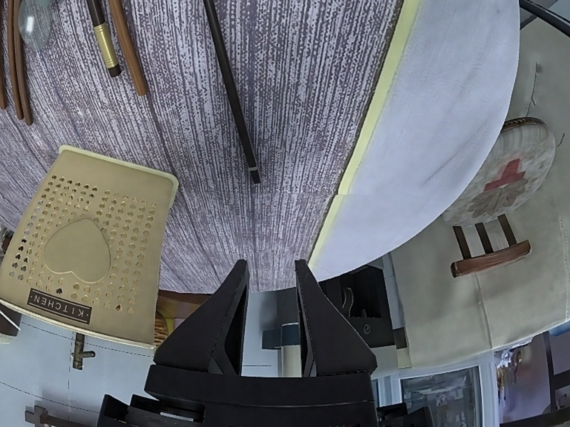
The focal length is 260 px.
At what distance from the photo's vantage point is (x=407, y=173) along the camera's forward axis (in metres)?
0.24

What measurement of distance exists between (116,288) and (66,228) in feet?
0.22

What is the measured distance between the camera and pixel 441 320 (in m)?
0.69

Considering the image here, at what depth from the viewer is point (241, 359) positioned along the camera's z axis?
114 mm

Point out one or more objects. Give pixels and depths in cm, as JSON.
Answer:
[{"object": "cream plastic utensil holder", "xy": [117, 201], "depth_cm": 19.1}, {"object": "black chopstick", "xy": [243, 134], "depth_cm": 19.0}, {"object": "brown chopstick", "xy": [28, 110], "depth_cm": 13.3}, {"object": "seat", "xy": [511, 173], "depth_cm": 40.0}]

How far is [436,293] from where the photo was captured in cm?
72.9

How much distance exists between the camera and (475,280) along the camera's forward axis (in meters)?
0.64

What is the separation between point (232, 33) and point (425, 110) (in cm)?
15.5

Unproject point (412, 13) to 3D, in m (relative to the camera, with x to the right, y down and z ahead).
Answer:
(0.079, -0.124, 0.112)

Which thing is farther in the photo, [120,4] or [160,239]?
[160,239]

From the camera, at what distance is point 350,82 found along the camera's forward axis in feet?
0.53

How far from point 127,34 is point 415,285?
38.50 inches

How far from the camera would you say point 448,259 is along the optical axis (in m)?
0.73

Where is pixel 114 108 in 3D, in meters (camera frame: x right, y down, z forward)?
(-0.136, -0.084, 0.162)

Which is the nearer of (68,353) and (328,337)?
(328,337)

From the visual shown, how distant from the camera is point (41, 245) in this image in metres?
0.18

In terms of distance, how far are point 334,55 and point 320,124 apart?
2.34 inches

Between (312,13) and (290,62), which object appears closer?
(312,13)
